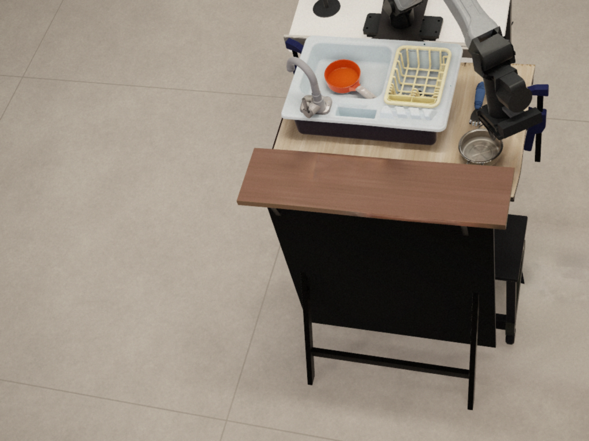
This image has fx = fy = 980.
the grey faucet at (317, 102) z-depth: 2.27m
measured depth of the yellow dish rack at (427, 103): 2.25m
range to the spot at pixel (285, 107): 2.33m
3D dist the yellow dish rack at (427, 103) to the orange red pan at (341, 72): 0.28m
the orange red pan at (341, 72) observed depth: 2.44m
